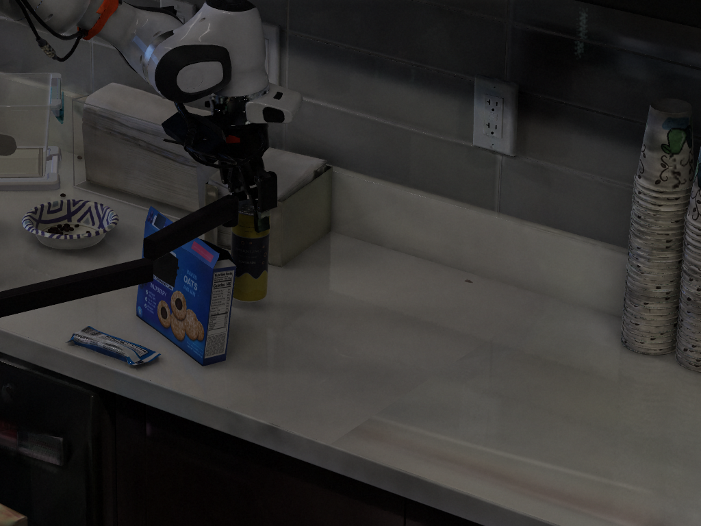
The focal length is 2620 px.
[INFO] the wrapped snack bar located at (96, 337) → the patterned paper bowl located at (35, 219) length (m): 0.43
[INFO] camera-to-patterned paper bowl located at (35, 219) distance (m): 4.15
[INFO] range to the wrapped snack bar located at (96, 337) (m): 3.78
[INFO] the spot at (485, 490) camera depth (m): 3.44
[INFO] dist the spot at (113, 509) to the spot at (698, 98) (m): 1.05
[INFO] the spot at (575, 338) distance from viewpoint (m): 3.86
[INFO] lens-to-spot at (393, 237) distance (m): 4.12
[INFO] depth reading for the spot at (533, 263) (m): 3.98
